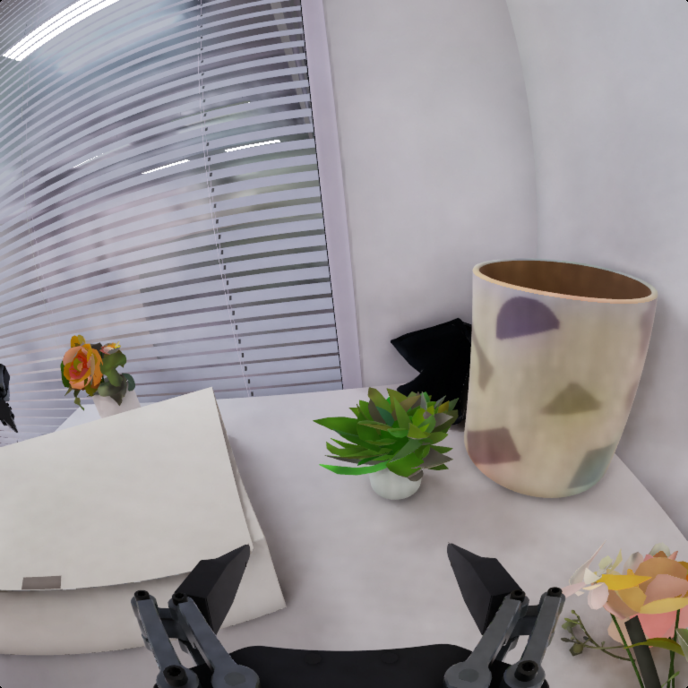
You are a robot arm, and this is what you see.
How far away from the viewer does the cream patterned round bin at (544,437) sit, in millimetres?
~231 mm
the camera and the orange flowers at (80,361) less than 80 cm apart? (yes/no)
yes
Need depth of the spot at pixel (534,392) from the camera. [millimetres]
~226 mm
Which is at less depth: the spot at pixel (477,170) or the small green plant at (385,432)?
the small green plant at (385,432)
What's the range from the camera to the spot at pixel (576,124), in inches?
~10.5 in
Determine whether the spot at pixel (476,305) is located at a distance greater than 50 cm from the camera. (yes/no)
no
